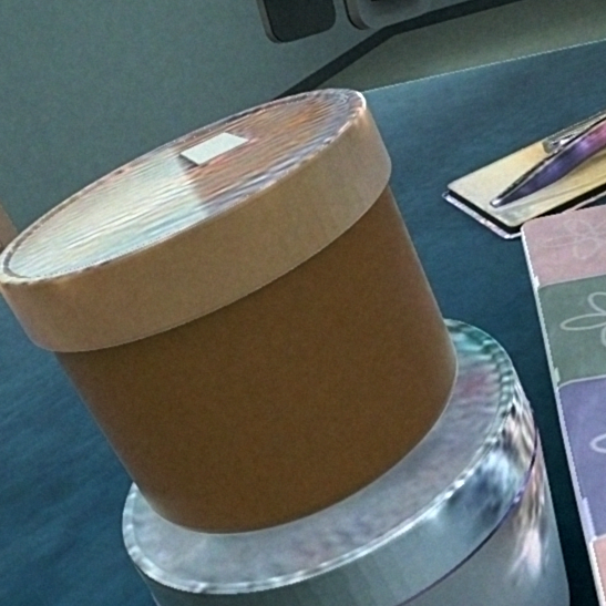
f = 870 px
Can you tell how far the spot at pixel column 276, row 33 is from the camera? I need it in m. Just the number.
0.265

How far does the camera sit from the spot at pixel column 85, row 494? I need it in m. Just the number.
0.362

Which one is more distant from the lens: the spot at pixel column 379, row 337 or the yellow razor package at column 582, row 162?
yellow razor package at column 582, row 162

